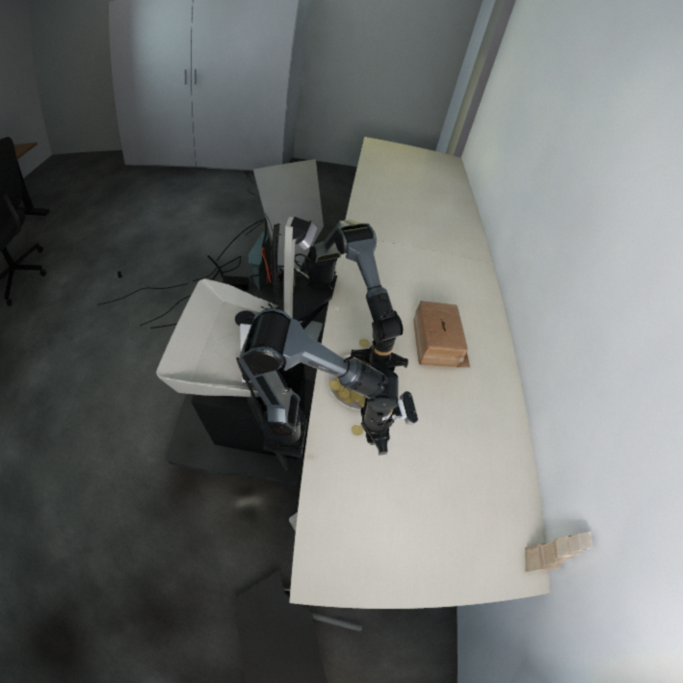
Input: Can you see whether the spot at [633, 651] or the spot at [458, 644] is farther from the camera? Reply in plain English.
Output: Looks like the spot at [458, 644].
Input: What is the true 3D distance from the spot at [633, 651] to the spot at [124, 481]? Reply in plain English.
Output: Best guess: 199.1 centimeters.
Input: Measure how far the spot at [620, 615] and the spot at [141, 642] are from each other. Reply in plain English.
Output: About 174.9 centimeters.
